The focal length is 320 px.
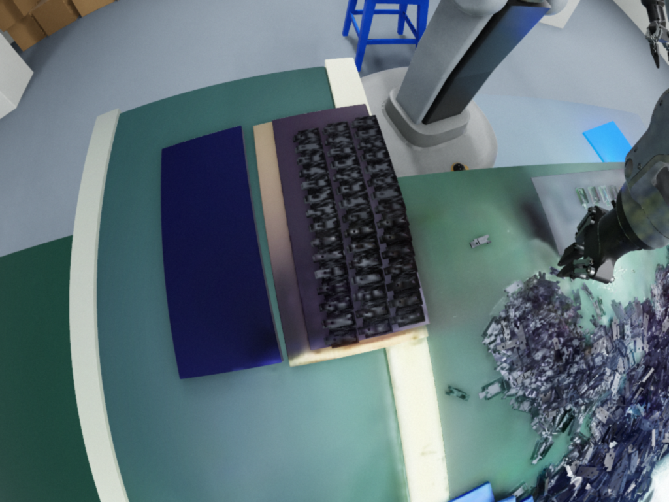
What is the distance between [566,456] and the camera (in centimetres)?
29.9

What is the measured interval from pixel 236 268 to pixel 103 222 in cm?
25.3

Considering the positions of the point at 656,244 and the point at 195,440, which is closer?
the point at 656,244

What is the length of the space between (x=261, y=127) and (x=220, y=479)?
0.488 meters

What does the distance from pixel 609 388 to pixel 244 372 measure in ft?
1.774

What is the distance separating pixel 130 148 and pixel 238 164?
222 millimetres

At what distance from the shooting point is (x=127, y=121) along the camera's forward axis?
0.453 meters

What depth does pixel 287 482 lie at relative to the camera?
0.310m

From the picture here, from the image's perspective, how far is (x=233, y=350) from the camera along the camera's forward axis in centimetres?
33.8

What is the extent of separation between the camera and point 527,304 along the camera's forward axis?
364 mm

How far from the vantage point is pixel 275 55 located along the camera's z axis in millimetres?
1403

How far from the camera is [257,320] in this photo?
0.348 meters

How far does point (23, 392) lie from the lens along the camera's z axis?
31.0cm

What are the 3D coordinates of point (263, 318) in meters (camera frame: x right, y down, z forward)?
(-0.081, 0.077, 0.349)

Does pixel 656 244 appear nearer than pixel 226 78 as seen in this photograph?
Yes

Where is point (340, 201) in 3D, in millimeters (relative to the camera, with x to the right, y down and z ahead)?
(8, -60, 382)

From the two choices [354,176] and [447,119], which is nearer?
[354,176]
